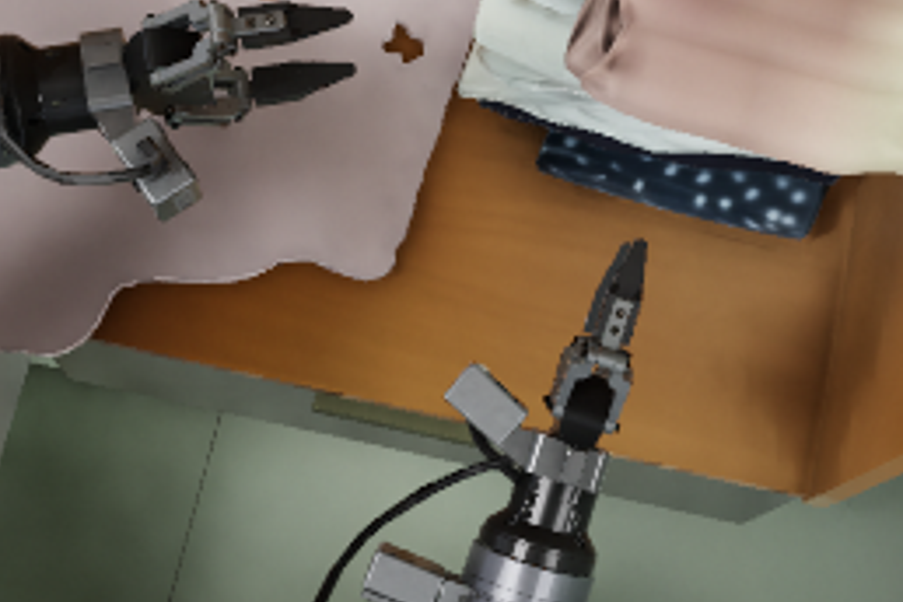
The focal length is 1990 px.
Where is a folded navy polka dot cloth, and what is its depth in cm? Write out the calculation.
Location: (733, 204)
Opposite edges: (539, 157), (818, 213)
Span in pixels = sqrt((818 - 539)**2 + (213 - 157)**2) = 285 px
Physical span ~ 22.0 cm
Distance = focal length * physical span / span in pixels = 1990 * 22.0 / 285 = 153.6 cm
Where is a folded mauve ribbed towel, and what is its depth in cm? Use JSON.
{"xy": [764, 1], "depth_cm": 120.2}
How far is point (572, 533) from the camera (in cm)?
113.9
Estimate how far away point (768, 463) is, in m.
1.514
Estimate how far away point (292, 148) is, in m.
1.508
